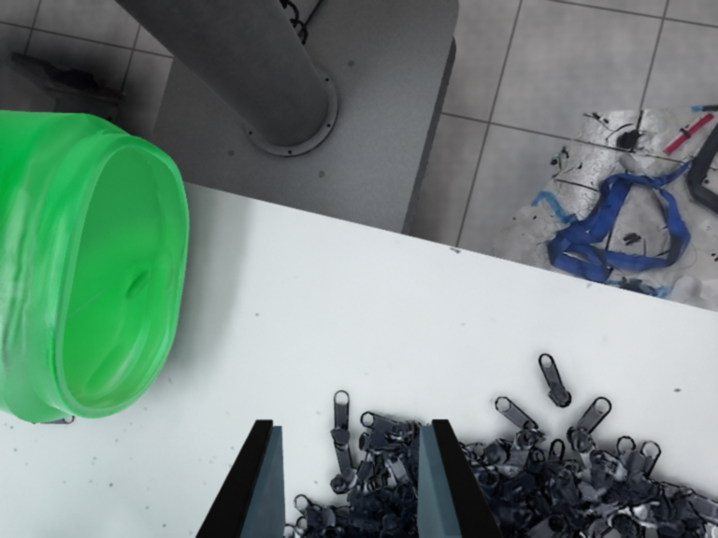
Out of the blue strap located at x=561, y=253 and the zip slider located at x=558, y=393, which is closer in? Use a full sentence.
Comparing the blue strap located at x=561, y=253 with the zip slider located at x=558, y=393, the nearer to the camera is the zip slider.
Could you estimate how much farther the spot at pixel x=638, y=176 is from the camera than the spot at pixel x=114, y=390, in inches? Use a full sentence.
Subtracting the depth of the spot at pixel x=114, y=390 from that of the spot at pixel x=638, y=176 gives 37.0 in.
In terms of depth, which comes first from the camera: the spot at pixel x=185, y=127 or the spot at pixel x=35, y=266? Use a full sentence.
Of the spot at pixel x=185, y=127 and the spot at pixel x=35, y=266, nearest the camera position is the spot at pixel x=35, y=266.
